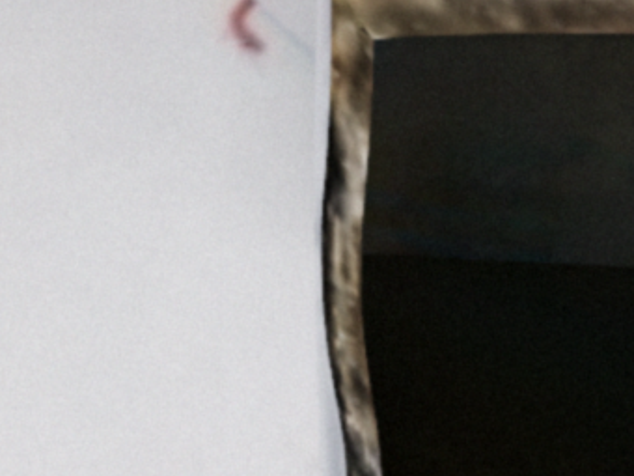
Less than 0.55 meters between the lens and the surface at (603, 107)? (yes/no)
Yes

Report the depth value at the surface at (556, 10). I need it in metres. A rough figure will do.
Roughly 0.10 meters

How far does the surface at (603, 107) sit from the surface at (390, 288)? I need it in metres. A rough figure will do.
Roughly 0.05 meters

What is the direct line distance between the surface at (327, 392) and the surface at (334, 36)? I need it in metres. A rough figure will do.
Roughly 0.04 meters

